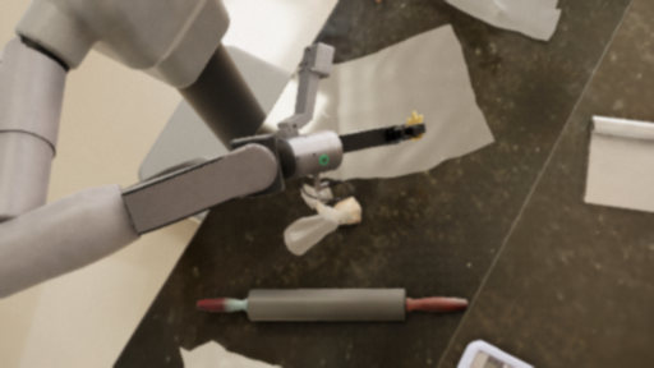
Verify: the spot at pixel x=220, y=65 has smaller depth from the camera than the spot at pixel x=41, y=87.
No.
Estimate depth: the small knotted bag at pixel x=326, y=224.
125.3 cm.
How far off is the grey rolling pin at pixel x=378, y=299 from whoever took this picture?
117.0 cm.
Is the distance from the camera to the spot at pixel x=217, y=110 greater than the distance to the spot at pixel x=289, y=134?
Yes.
